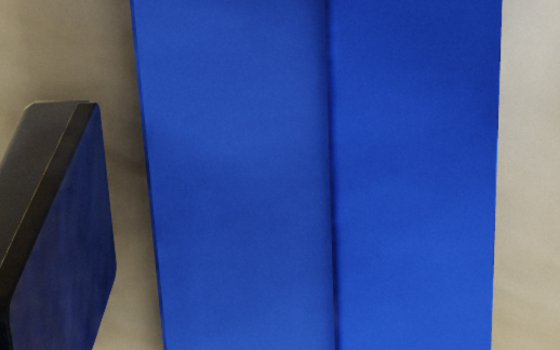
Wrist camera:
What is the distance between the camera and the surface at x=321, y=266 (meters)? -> around 0.158 meters
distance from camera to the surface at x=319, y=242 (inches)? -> around 6.2 inches
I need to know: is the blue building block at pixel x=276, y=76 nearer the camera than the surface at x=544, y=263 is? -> yes
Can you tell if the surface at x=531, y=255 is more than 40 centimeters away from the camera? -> no
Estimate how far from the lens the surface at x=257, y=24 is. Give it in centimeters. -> around 14.2 centimeters
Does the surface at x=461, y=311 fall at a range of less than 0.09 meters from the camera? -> no
